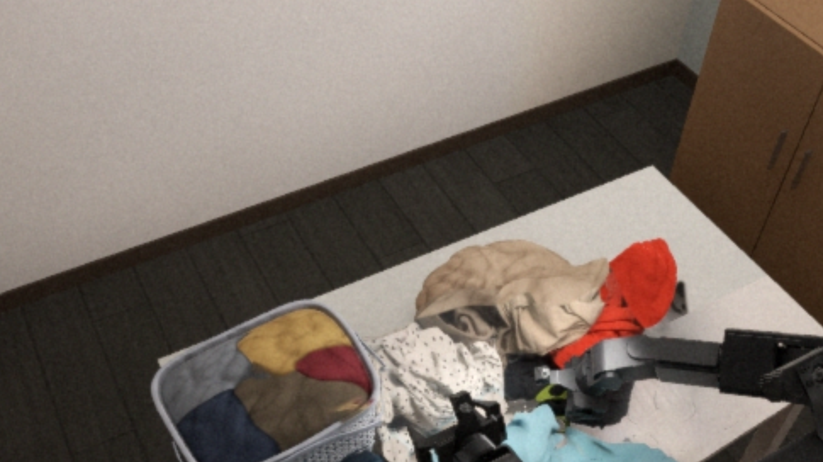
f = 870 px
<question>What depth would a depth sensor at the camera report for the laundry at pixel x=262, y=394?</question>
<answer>Roughly 138 centimetres.</answer>
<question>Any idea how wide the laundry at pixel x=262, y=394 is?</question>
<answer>31 centimetres</answer>
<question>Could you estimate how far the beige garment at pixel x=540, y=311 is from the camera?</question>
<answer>Roughly 161 centimetres.</answer>
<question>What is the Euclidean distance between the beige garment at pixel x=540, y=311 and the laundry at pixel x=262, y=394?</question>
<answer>Close to 54 centimetres.</answer>
